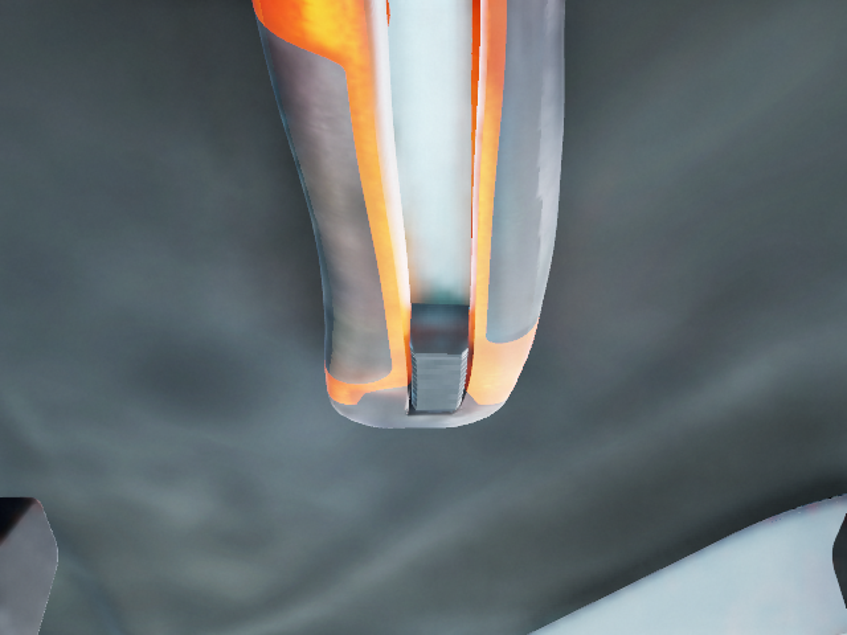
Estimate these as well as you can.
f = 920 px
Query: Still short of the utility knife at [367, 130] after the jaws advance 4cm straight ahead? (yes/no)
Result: no
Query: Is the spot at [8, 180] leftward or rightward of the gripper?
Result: My answer: left.
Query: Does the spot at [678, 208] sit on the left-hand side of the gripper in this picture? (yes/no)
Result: no
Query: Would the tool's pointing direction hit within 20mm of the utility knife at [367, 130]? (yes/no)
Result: no
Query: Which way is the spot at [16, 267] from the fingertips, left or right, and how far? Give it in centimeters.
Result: For the spot at [16, 267]: 8.2cm left.
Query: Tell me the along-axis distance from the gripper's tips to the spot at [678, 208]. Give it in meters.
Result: 0.078m.
